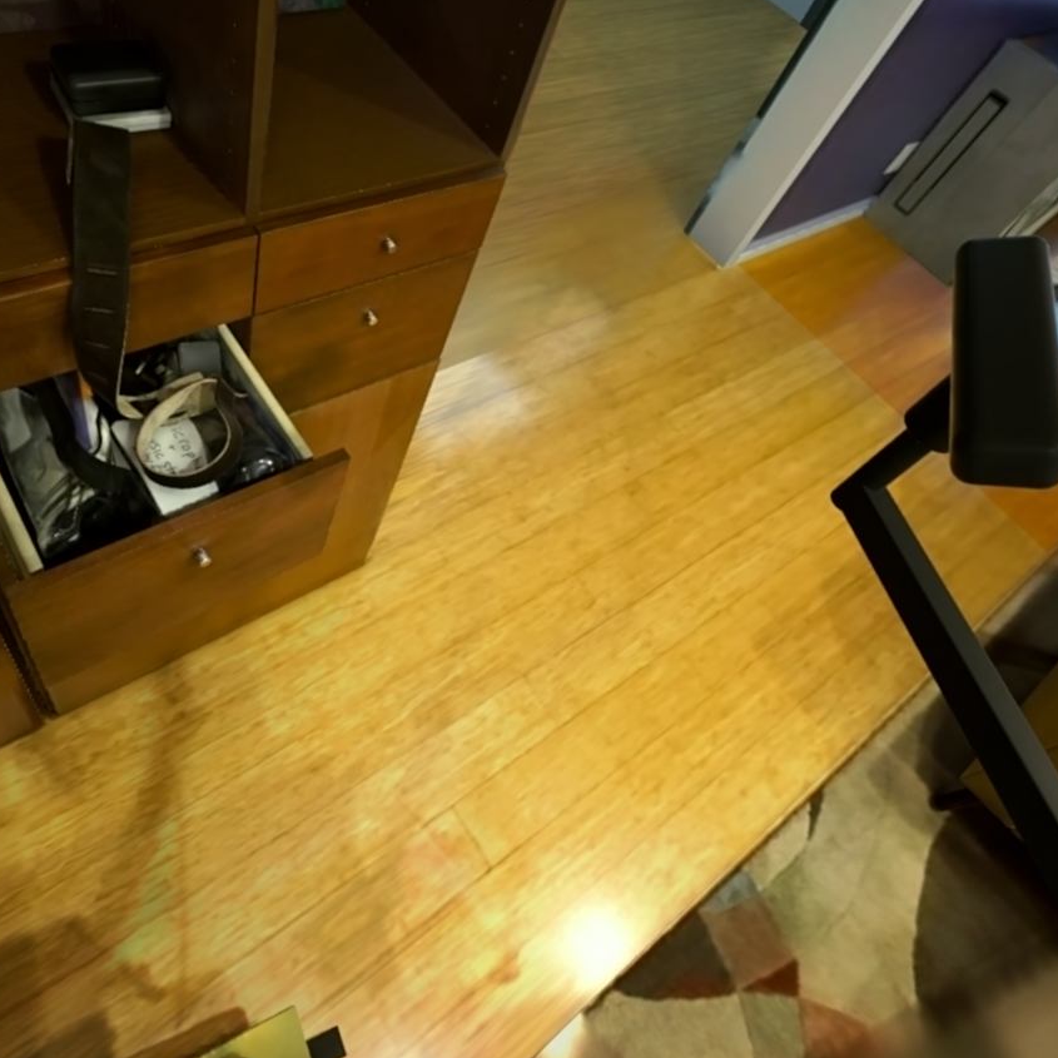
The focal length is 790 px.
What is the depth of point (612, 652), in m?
1.871
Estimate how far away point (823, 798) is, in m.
1.770
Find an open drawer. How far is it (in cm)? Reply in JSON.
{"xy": [122, 601], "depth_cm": 80.2}
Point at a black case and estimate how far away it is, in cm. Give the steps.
Location: (134, 88)
Edges: (55, 81), (161, 72)
Span in pixels = √((161 − 55)² + (81 − 72)²) = 106 px
Real span ≈ 11.2 cm
Distance from the camera = focal length × real span ÷ span in pixels = 790 × 11.2 ÷ 106 = 83.5 cm
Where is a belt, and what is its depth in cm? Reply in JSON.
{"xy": [107, 149], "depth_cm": 75.5}
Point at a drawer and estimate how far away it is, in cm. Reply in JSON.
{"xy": [342, 251], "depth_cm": 94.0}
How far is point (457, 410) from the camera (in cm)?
219.9
